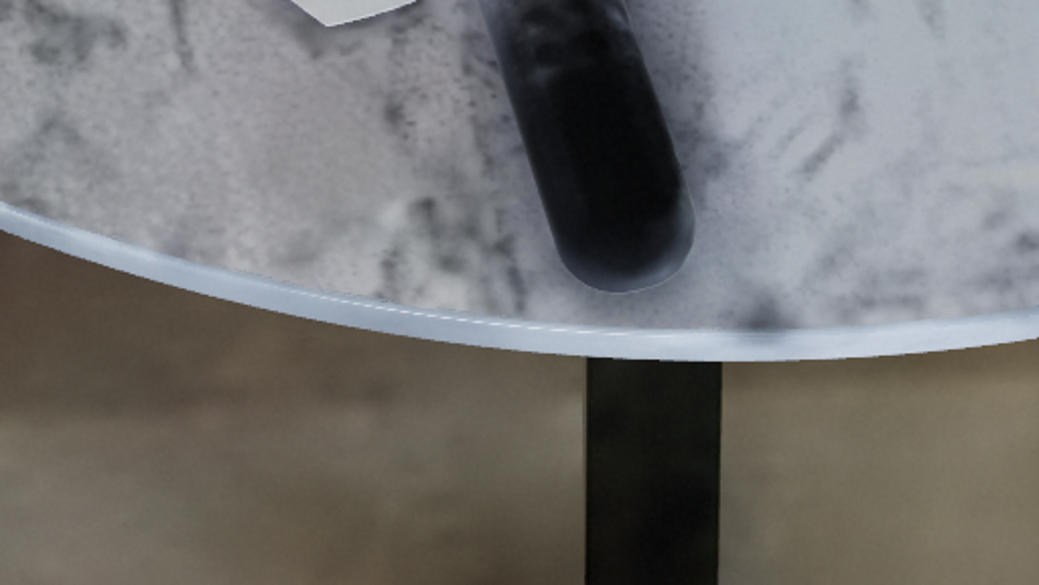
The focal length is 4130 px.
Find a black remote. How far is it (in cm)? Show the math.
Location: (575, 106)
Endpoints: (526, 156), (663, 112)
Span in pixels = √((663 − 526)² + (156 − 112)²) = 144 px
Actual span ≈ 3.9 cm
Depth = focal length × actual span / span in pixels = 4130 × 3.9 / 144 = 111.9 cm
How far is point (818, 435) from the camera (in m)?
1.875
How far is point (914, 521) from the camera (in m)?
1.859
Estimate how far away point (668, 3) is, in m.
1.145
